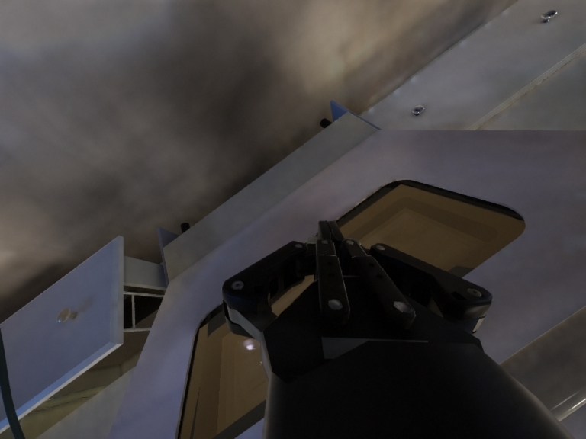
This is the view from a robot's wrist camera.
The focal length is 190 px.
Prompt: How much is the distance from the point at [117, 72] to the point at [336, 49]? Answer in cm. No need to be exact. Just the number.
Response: 57

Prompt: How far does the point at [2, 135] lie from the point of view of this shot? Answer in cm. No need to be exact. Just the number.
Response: 38

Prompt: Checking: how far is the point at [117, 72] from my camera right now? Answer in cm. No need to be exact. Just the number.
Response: 39

